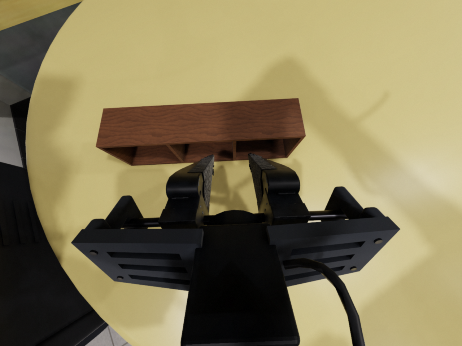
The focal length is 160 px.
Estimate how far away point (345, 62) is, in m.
0.301
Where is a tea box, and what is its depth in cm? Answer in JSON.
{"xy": [161, 141], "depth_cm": 18.8}
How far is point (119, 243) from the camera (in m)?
0.070
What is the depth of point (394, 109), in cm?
27.1
